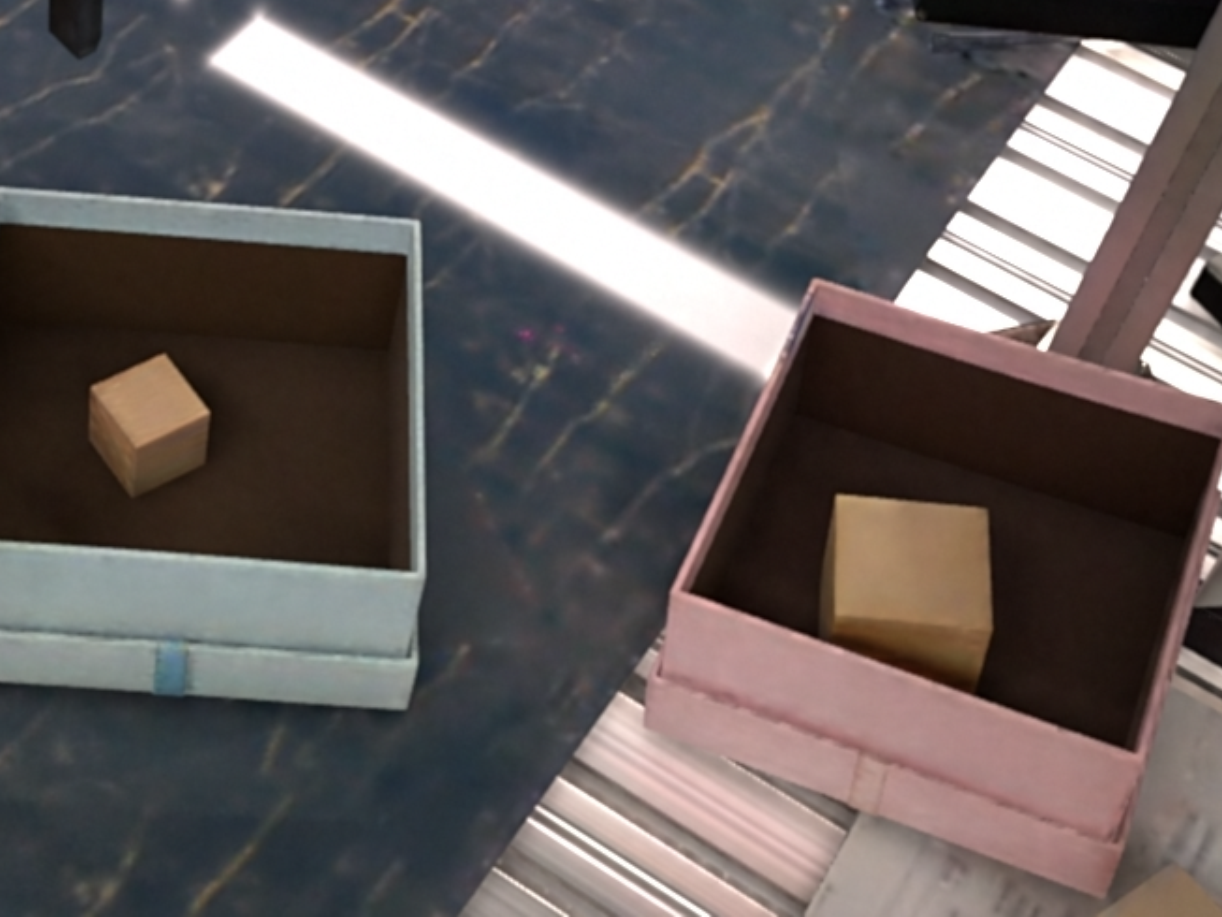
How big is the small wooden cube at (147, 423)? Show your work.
Real size ≈ 4.0 cm
Opposite edges: (123, 372), (173, 477)
Size in pixels = √((173 − 123)² + (477 − 372)²) = 116 px
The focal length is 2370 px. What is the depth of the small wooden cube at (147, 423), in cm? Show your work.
Depth = focal length × real size ÷ size in pixels = 2370 × 4.0 ÷ 116 = 81.7 cm
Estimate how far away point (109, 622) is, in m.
0.735
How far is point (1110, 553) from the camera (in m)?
0.808
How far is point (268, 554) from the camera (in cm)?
79.5
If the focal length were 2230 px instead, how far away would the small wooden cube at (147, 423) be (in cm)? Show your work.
Depth = focal length × real size ÷ size in pixels = 2230 × 4.0 ÷ 116 = 76.9 cm
